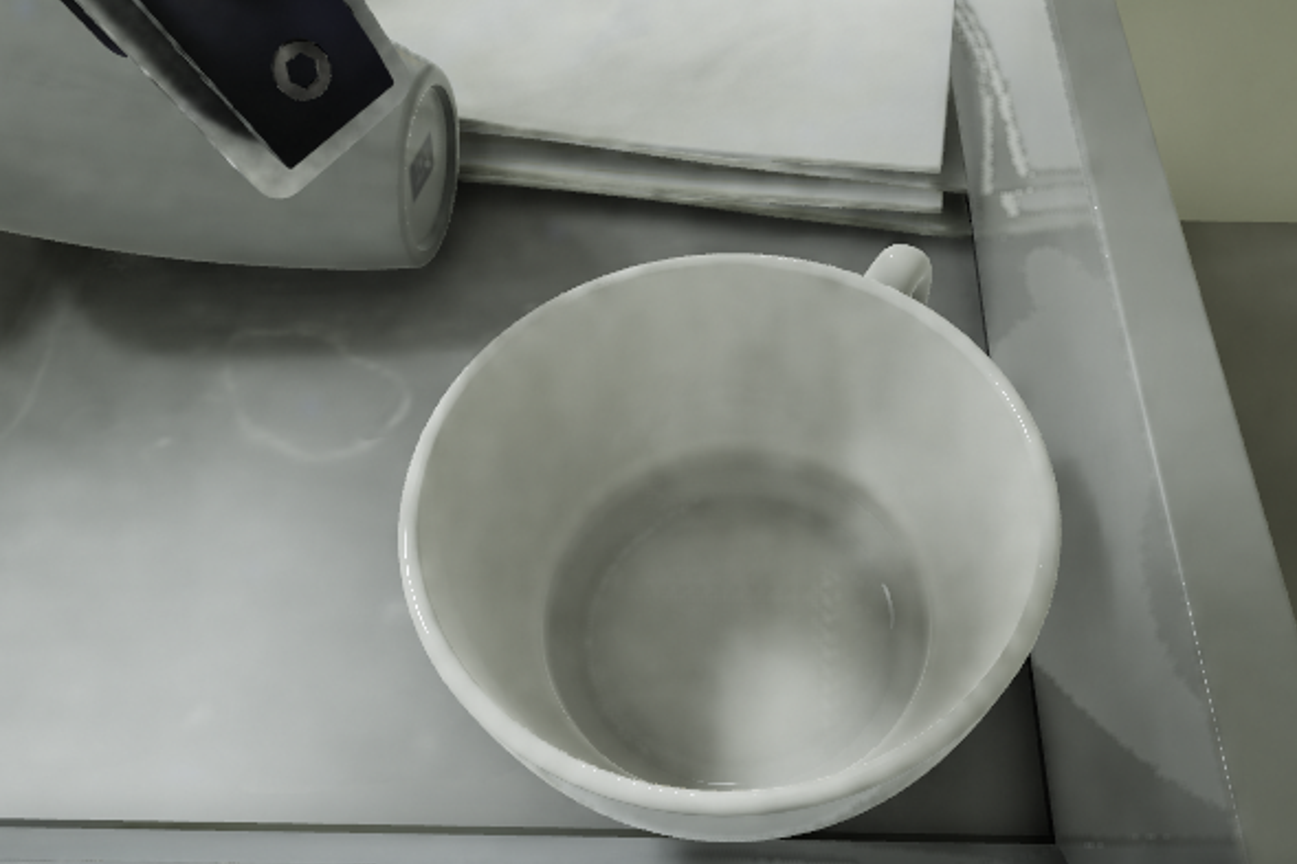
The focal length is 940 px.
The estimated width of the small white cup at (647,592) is 10 cm.
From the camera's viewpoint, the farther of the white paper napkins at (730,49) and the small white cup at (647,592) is the white paper napkins.
